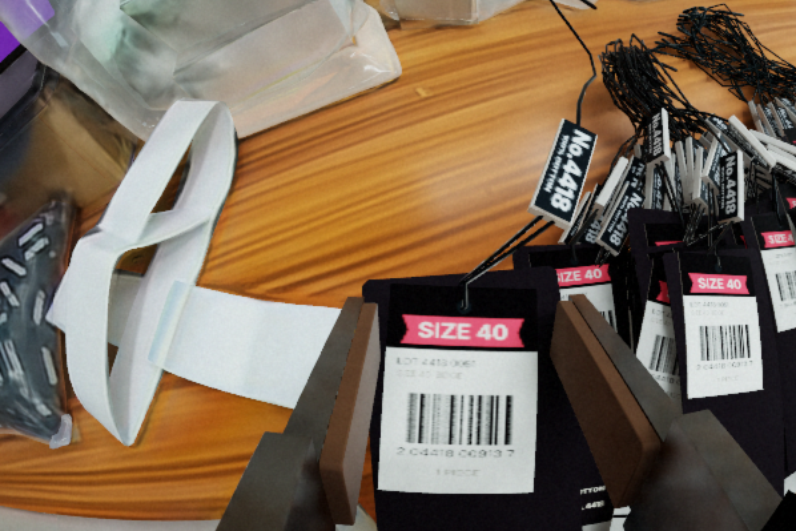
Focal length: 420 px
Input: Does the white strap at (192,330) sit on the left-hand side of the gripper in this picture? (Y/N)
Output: Y
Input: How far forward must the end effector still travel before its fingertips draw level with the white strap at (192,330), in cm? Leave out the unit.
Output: 8.1
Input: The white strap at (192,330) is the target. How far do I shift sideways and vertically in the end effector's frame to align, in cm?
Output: left 12.7, down 5.6
